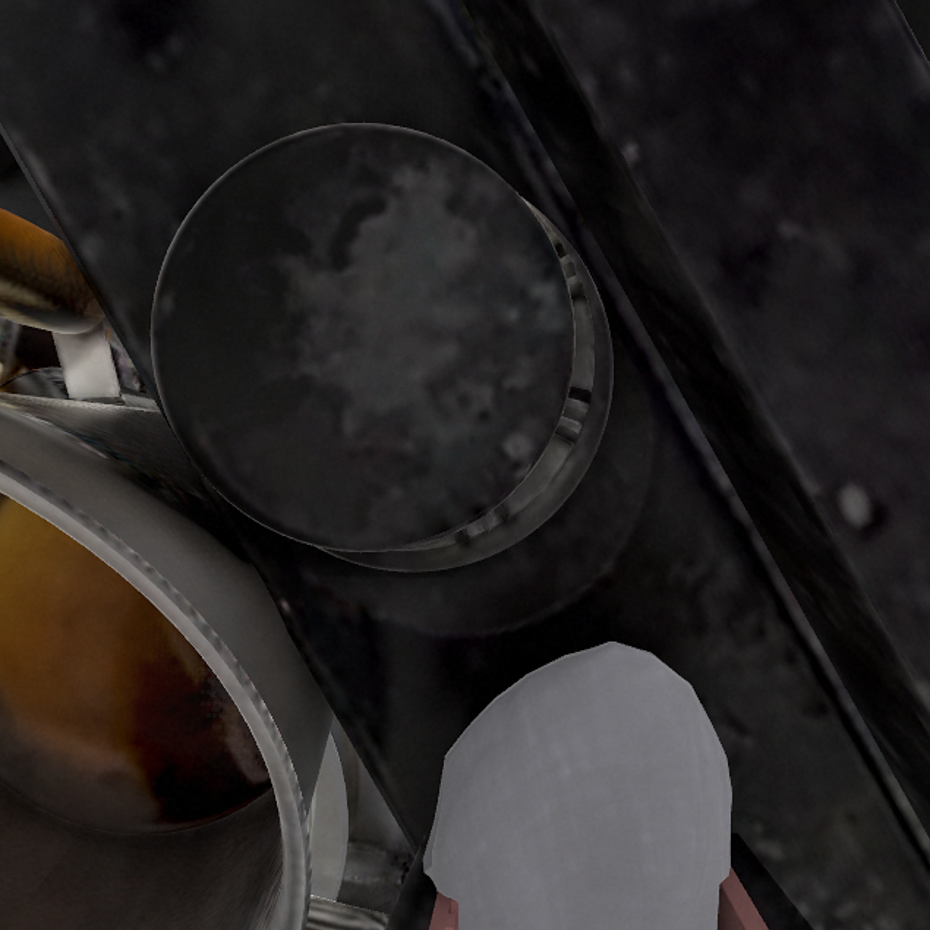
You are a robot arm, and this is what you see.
Measure the width of the round container at (x=340, y=390) from the image. Report lengths in millimeters. Leave out the unit.
Answer:
68
Let me know the depth of the round container at (x=340, y=390). Report lengths in millimeters. Leave out the unit.
Answer:
71
